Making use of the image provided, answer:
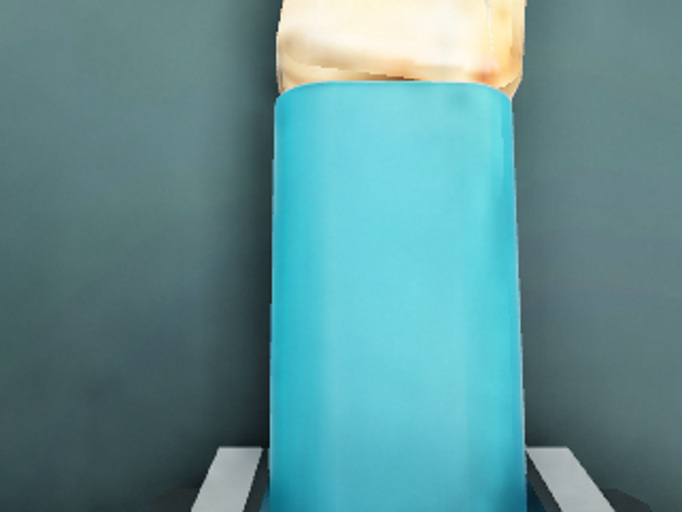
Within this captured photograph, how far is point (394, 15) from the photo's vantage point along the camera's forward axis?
0.374 ft

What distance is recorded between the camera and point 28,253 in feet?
0.440

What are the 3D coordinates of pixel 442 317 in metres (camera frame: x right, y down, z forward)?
(0.011, 0.006, 0.107)

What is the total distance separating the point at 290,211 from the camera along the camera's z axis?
0.363ft

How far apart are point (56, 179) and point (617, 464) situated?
0.082 meters

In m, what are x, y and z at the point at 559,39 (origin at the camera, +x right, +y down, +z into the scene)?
(0.030, -0.030, 0.138)

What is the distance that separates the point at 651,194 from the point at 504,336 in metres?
0.041

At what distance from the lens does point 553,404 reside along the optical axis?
5.19 inches

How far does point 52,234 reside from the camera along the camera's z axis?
0.135 m

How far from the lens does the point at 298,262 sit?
4.28 inches

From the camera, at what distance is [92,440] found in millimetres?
131

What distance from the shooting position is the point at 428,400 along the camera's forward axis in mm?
105

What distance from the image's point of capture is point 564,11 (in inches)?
5.47

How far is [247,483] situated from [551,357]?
4.7 centimetres

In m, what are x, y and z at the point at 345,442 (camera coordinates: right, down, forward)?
(0.000, 0.019, 0.104)

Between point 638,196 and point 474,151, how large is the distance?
36 millimetres

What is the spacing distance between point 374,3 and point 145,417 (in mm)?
60

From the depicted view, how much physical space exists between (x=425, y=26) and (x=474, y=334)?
3.5 centimetres
